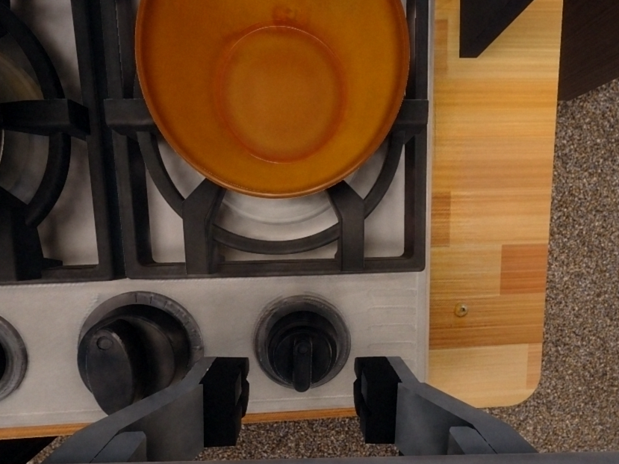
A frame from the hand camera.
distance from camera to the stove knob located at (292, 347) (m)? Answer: 0.111 metres
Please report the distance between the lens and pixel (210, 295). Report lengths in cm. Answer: 12.5 centimetres
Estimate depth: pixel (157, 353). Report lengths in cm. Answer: 11.3 centimetres
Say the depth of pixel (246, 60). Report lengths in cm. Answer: 10.3 centimetres
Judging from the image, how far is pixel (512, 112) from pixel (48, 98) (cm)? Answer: 21.5 centimetres
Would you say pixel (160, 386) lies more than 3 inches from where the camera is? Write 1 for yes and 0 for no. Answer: 1
